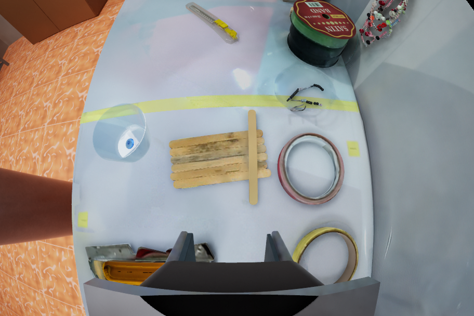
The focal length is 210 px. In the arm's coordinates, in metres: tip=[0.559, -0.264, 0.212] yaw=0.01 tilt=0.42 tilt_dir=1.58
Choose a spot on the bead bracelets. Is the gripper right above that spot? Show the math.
Bead bracelets: at (379, 17)
Where the gripper would land: (229, 227)
Offset right in the image ≈ 0.162 m
Offset up in the image ≈ 0.218 m
Image right, in the arm's axes = (cos(yaw), sin(yaw)) = (cos(0.01), sin(0.01)) = (1.000, 0.010)
Image up, in the arm's axes = (-sin(yaw), cos(yaw)) = (-0.010, 1.000)
Move = offset right × image right + offset up × image up = 0.162 × (1.000, 0.010) + 0.218 × (-0.010, 1.000) = (0.160, 0.220) m
Goal = tip + move = (0.559, -0.264) + (0.160, 0.220) = (0.719, -0.044) m
Distance to move = √(0.160² + 0.220²) = 0.272 m
Lined up (within 0.02 m)? 0.272 ≥ 0.02, so no
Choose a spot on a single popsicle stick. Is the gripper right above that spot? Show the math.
Single popsicle stick: at (254, 194)
Where the gripper would land: (229, 227)
Offset right in the image ≈ 0.027 m
Offset up in the image ≈ 0.037 m
Image right, in the arm's axes = (cos(yaw), sin(yaw)) = (cos(0.01), sin(0.01)) = (1.000, 0.010)
Image up, in the arm's axes = (-sin(yaw), cos(yaw)) = (-0.010, 1.000)
Move = offset right × image right + offset up × image up = 0.027 × (1.000, 0.010) + 0.037 × (-0.010, 1.000) = (0.027, 0.037) m
Goal = tip + move = (0.559, -0.264) + (0.027, 0.037) = (0.586, -0.227) m
Distance to move = √(0.027² + 0.037²) = 0.046 m
Lined up (within 0.02 m)? 0.046 ≥ 0.02, so no
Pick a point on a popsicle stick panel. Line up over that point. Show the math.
Popsicle stick panel: at (229, 160)
Where the gripper would land: (229, 227)
Offset right in the image ≈ 0.001 m
Offset up in the image ≈ 0.075 m
Image right, in the arm's axes = (cos(yaw), sin(yaw)) = (cos(0.01), sin(0.01)) = (1.000, 0.010)
Image up, in the arm's axes = (-sin(yaw), cos(yaw)) = (-0.010, 1.000)
Move = offset right × image right + offset up × image up = 0.001 × (1.000, 0.010) + 0.075 × (-0.010, 1.000) = (0.000, 0.075) m
Goal = tip + move = (0.559, -0.264) + (0.000, 0.075) = (0.559, -0.189) m
Distance to move = √(0.000² + 0.075²) = 0.075 m
Lined up to begin with (within 0.02 m)? 0.075 ≥ 0.02, so no
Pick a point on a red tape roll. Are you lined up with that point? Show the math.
Red tape roll: at (322, 199)
Where the gripper would land: (229, 227)
Offset right in the image ≈ 0.106 m
Offset up in the image ≈ 0.030 m
Image right, in the arm's axes = (cos(yaw), sin(yaw)) = (cos(0.01), sin(0.01)) = (1.000, 0.010)
Image up, in the arm's axes = (-sin(yaw), cos(yaw)) = (-0.010, 1.000)
Move = offset right × image right + offset up × image up = 0.106 × (1.000, 0.010) + 0.030 × (-0.010, 1.000) = (0.106, 0.031) m
Goal = tip + move = (0.559, -0.264) + (0.106, 0.031) = (0.665, -0.233) m
Distance to move = √(0.106² + 0.031²) = 0.110 m
Lined up (within 0.02 m)? 0.110 ≥ 0.02, so no
